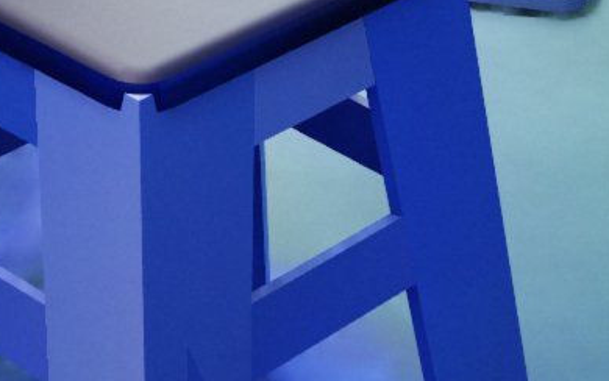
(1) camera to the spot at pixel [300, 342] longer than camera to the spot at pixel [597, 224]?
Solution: Nope.
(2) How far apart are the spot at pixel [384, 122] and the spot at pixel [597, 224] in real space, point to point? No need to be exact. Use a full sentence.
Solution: The distance of the spot at pixel [384, 122] from the spot at pixel [597, 224] is about 0.6 m.
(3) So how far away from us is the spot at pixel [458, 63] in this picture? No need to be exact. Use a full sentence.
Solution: The z-distance from the camera to the spot at pixel [458, 63] is 1.7 m.
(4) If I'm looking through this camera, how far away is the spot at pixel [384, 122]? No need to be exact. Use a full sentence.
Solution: From where the picture was taken, the spot at pixel [384, 122] is about 1.6 m away.
